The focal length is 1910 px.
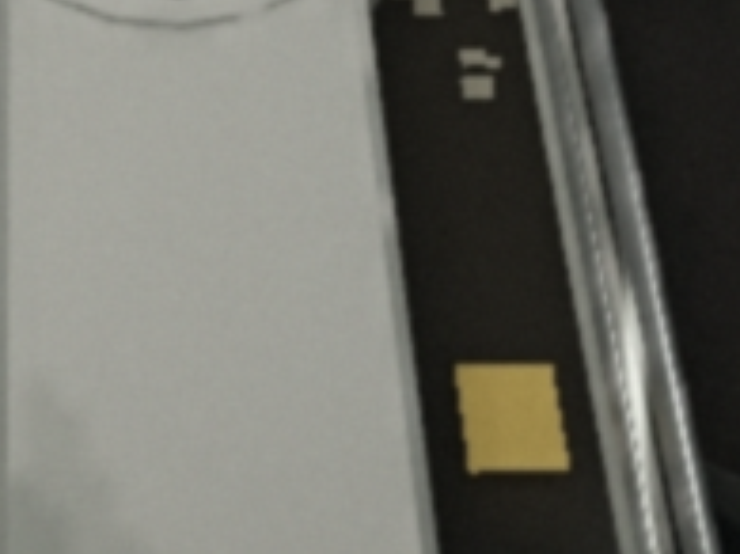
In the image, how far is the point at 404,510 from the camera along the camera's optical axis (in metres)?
0.080

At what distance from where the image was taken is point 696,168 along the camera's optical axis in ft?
0.553

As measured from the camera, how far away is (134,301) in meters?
0.083

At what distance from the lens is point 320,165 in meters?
0.087

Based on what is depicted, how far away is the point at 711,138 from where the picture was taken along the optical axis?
0.170 m

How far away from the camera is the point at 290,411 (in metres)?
0.081

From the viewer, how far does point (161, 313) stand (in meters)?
0.083

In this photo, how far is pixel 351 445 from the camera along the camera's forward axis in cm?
8.1

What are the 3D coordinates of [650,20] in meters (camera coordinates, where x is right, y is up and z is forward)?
(0.025, 0.023, 0.177)

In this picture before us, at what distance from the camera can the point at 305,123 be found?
8.8cm
